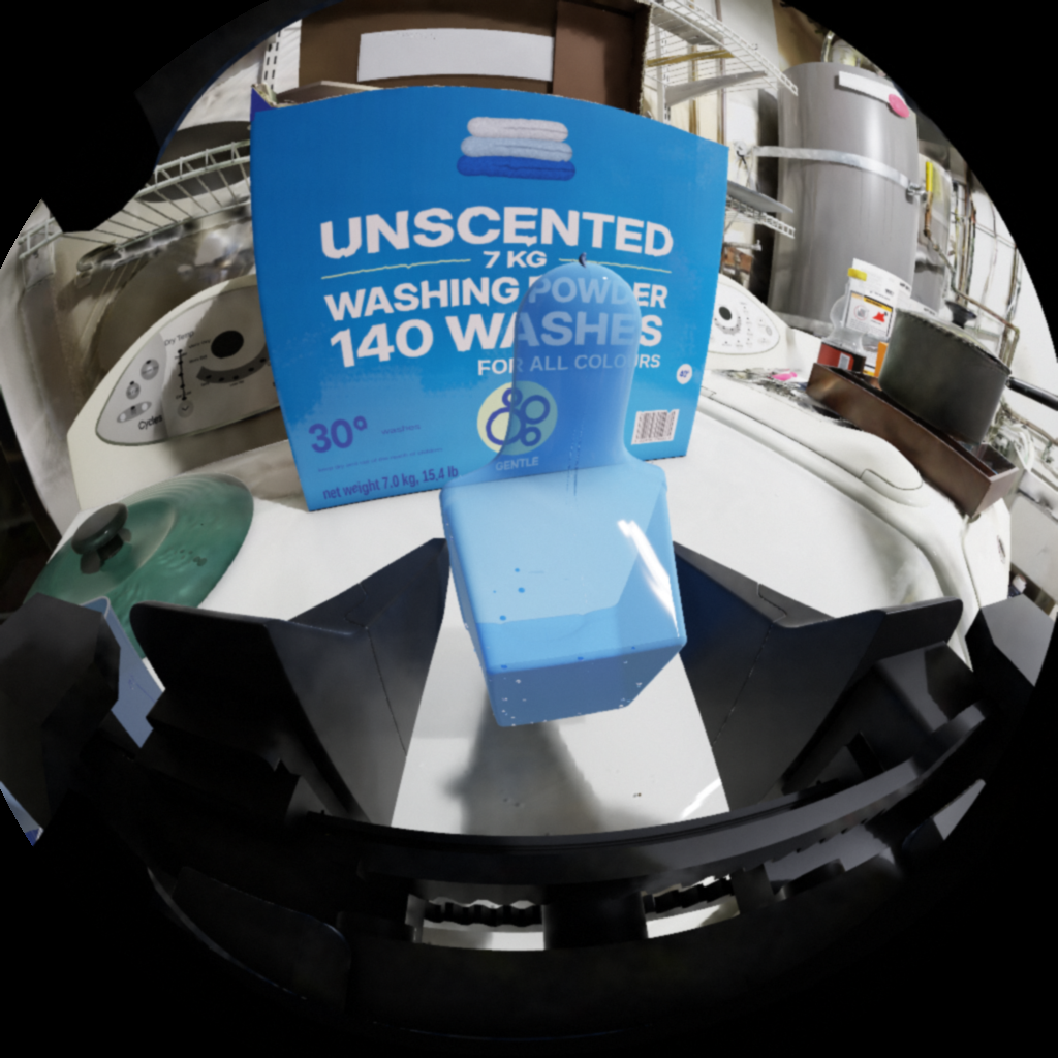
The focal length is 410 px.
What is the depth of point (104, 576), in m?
0.167
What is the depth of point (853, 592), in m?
0.185
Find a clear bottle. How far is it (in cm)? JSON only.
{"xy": [849, 350], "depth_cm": 51.7}
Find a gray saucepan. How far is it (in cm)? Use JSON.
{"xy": [919, 358], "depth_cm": 29.5}
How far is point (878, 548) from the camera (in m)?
0.217
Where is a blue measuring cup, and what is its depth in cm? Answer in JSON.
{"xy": [523, 576], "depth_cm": 8.5}
